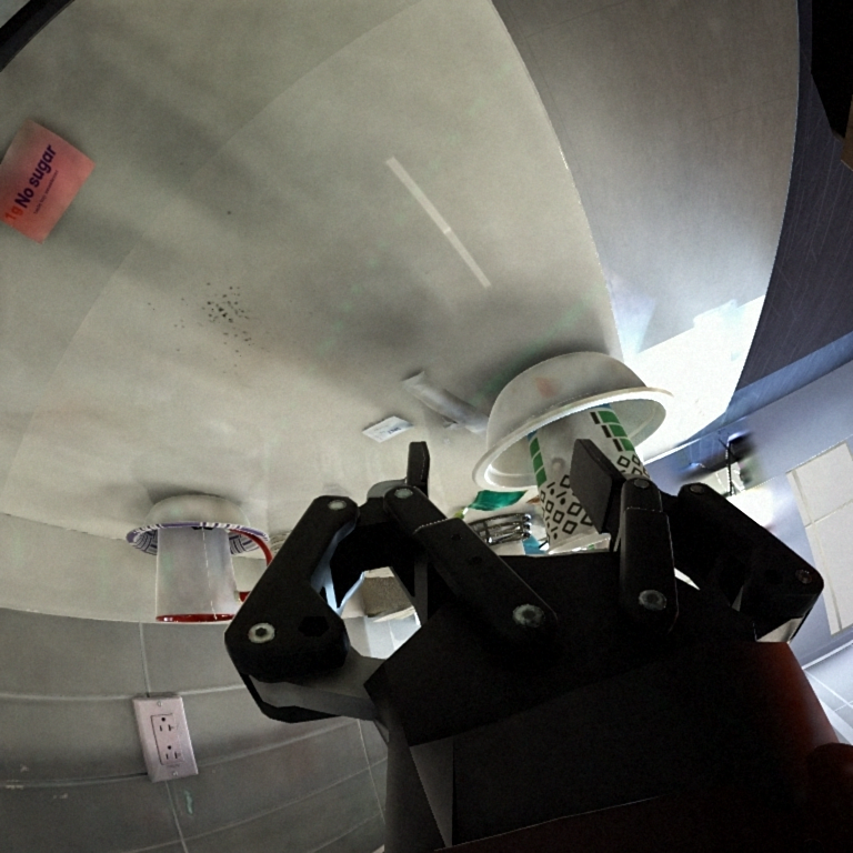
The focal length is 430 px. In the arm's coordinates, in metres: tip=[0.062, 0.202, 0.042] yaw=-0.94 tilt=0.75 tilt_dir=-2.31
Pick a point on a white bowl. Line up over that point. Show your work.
White bowl: pixel (569, 375)
Going straight down, the gripper lands at: (448, 297)
Offset right in the image ≈ 0.072 m
Offset up in the image ≈ -0.050 m
Image right, in the arm's axes = (cos(yaw), sin(yaw)) = (cos(-0.94), sin(-0.94)) = (0.590, -0.808)
Image up, in the arm's axes = (-sin(yaw), cos(yaw)) = (0.808, 0.590)
Move = offset right * image right + offset up * image up = 0.072 * (0.590, -0.808) + (-0.050) * (0.808, 0.590) = (0.002, -0.088) m
Goal = tip + move = (0.062, 0.202) + (0.002, -0.088) = (0.064, 0.114) m
Length of the move = sqrt(0.002^2 + (-0.088)^2) = 0.088 m
Lined up before the move (within 0.02 m)? 0.088 >= 0.02, so no
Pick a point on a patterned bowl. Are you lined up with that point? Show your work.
Patterned bowl: pixel (173, 513)
Going straight down, the gripper lands at: (448, 297)
Offset right in the image ≈ -0.247 m
Offset up in the image ≈ -0.175 m
Image right, in the arm's axes = (cos(yaw), sin(yaw)) = (cos(-0.94), sin(-0.94)) = (0.590, -0.808)
Image up, in the arm's axes = (-sin(yaw), cos(yaw)) = (0.808, 0.590)
Move = offset right * image right + offset up * image up = -0.247 * (0.590, -0.808) + (-0.175) * (0.808, 0.590) = (-0.287, 0.096) m
Goal = tip + move = (0.062, 0.202) + (-0.287, 0.096) = (-0.225, 0.298) m
Length of the move = sqrt((-0.287)^2 + 0.096^2) = 0.303 m
Lined up (within 0.02 m)? 0.303 >= 0.02, so no
